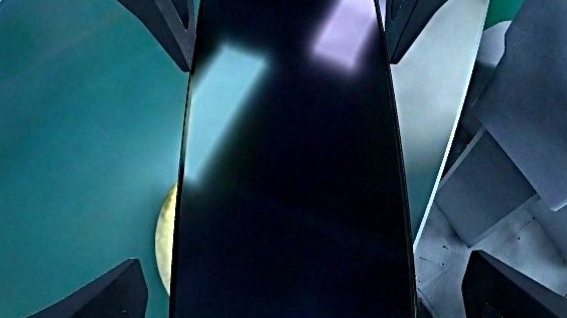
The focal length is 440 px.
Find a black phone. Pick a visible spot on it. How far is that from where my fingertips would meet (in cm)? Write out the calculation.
Where the fingertips would meet: at (304, 276), depth ~ 11.3 cm
Black phone: at (306, 208), depth ~ 12.6 cm
Forward = object depth - fingertip depth = 12.6 - 11.3 = 1.3 cm
Right of the fingertips ~ 0.1 cm
Down from the fingertips ~ -1.7 cm
Straight-line distance = sqrt(forward**2 + right**2 + down**2) = sqrt(1.3**2 + 0.1**2 + (-1.7)**2) = 2.1 cm
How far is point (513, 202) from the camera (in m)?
0.53
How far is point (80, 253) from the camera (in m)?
0.22
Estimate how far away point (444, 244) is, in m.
0.71
